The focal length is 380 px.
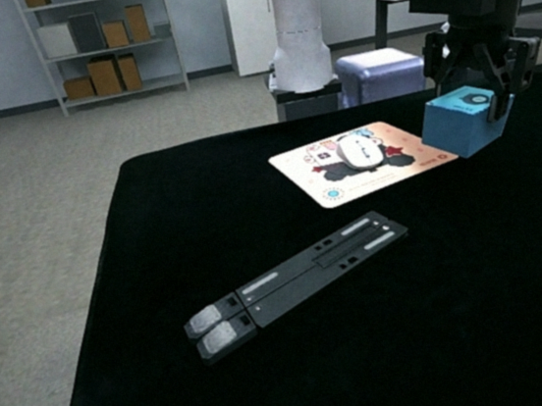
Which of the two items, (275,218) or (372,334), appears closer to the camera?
(372,334)

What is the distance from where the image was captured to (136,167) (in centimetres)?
76.4

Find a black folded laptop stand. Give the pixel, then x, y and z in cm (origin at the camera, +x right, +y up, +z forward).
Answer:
(301, 279), at (3.4, -8.4, 42.5)

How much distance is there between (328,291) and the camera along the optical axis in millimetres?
422

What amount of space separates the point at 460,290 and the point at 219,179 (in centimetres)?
41.9

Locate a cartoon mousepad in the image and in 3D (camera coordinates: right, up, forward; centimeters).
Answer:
(325, 177), at (8.9, 4.1, 62.4)

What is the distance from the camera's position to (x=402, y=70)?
1.031 meters

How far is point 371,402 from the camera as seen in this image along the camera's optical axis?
315 millimetres

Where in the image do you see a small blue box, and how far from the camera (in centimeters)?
(451,114), 50.0 centimeters

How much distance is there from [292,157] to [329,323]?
0.377 meters

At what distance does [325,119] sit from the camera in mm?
841

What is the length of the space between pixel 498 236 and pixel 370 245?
0.507ft

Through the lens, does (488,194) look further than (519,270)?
Yes

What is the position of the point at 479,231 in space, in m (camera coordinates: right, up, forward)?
(0.256, -0.035, 0.468)

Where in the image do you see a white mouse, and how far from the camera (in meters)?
[352, 152], 0.637 meters

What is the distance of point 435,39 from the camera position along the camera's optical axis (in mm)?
516

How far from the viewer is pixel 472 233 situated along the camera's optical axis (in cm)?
46.7

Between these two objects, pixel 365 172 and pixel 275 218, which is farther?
pixel 365 172

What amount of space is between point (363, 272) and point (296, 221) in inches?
5.29

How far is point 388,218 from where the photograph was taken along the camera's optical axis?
51.6 centimetres

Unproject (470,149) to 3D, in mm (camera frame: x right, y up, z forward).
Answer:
(265, 71, 504)
